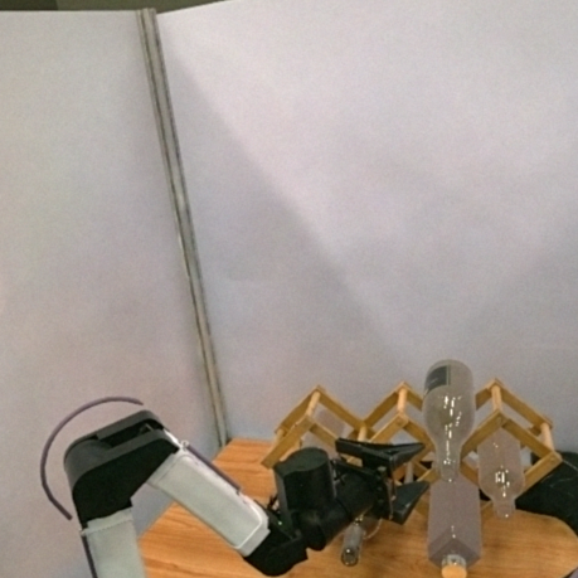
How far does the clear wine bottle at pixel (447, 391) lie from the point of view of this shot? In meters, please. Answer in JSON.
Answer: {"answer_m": 1.19}
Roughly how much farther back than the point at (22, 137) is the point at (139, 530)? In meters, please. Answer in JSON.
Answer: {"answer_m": 0.26}
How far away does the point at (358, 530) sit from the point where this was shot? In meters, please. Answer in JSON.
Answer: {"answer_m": 1.16}
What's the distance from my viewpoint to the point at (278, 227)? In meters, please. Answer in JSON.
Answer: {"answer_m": 1.53}
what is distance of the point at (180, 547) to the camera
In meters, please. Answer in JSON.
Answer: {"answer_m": 1.33}
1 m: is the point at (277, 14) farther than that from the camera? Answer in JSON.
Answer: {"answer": true}
